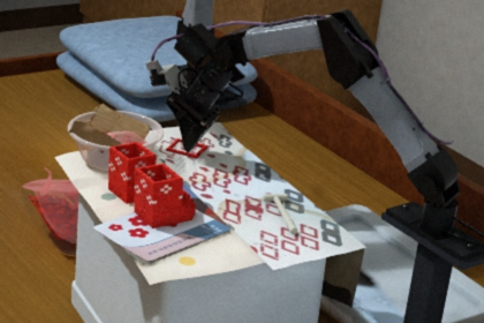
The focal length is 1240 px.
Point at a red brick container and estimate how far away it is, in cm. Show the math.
Pixel: (163, 202)
Endpoints: (155, 165), (168, 224)
Span in the image = √((168 − 155)² + (224 − 165)²) = 60 px
Physical span ≈ 11.4 cm
Distance from the camera = focal length × physical span ÷ span in the image = 1240 × 11.4 ÷ 60 = 235.6 cm
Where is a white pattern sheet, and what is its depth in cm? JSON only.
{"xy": [222, 173], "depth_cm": 251.6}
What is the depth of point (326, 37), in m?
2.265
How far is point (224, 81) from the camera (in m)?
2.446
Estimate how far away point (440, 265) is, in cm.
236.9
